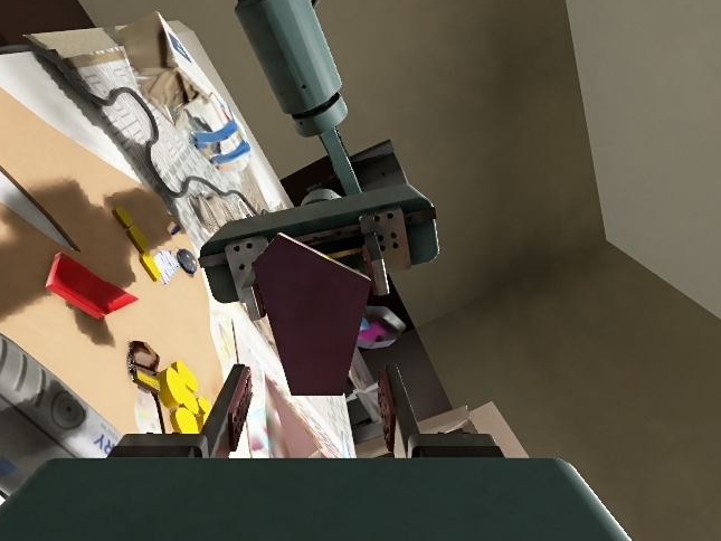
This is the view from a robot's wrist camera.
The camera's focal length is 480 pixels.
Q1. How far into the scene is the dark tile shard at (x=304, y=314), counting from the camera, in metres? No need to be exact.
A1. 0.23 m

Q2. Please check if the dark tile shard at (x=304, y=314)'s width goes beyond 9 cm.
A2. no

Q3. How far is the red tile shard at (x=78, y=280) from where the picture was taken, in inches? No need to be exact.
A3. 12 in

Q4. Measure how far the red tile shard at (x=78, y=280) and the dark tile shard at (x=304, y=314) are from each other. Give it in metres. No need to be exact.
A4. 0.17 m

